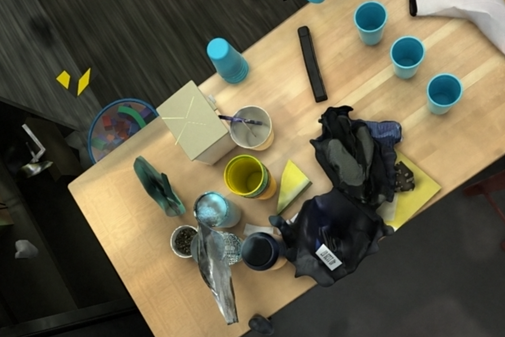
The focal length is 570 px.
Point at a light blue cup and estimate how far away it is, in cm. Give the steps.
Pixel: (407, 63)
Edge pixels: (391, 57), (423, 57)
Apparent size = 423 − 391 = 32 px
True size ≈ 7.1 cm
Distance = focal length × true size ÷ apparent size = 570 × 7.1 ÷ 32 = 126.5 cm
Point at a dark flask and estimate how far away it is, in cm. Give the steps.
Pixel: (266, 253)
Edge pixels: (264, 232), (264, 270)
Apparent size = 270 − 232 = 38 px
True size ≈ 8.4 cm
Distance = focal length × true size ÷ apparent size = 570 × 8.4 ÷ 38 = 126.0 cm
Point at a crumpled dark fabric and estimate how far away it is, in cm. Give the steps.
Pixel: (315, 246)
Edge pixels: (285, 257), (370, 218)
Apparent size = √((370 − 285)² + (257 − 218)²) = 94 px
True size ≈ 21.9 cm
Distance = focal length × true size ÷ apparent size = 570 × 21.9 ÷ 94 = 132.8 cm
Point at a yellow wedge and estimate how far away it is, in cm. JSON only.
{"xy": [295, 177], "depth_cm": 138.8}
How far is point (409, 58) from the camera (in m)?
1.404
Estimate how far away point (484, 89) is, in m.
1.357
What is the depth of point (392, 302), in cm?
231.0
